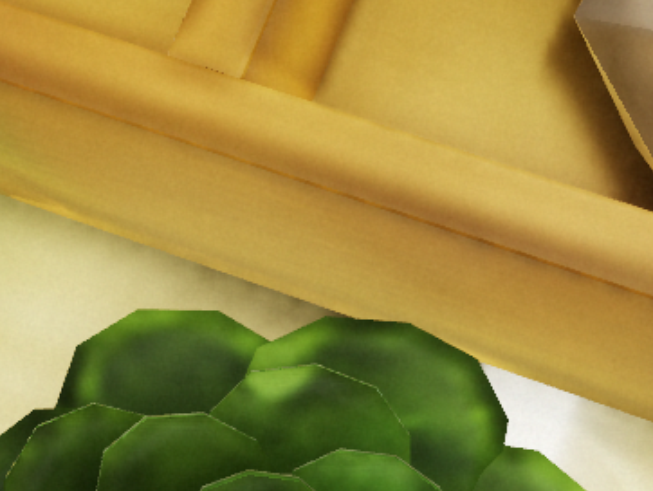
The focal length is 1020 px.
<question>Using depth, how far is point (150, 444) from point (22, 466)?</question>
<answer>0.012 meters</answer>
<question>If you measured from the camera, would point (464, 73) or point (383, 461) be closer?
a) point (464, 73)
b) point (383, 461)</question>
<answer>b)</answer>
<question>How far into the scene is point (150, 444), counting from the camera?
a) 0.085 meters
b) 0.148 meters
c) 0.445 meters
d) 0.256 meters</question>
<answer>a)</answer>
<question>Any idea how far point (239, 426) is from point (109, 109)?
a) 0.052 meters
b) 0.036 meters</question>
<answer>b)</answer>
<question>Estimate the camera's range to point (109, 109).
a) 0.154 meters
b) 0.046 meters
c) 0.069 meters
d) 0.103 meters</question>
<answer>d)</answer>
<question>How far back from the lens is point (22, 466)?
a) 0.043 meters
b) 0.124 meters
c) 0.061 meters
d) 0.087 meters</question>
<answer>d)</answer>
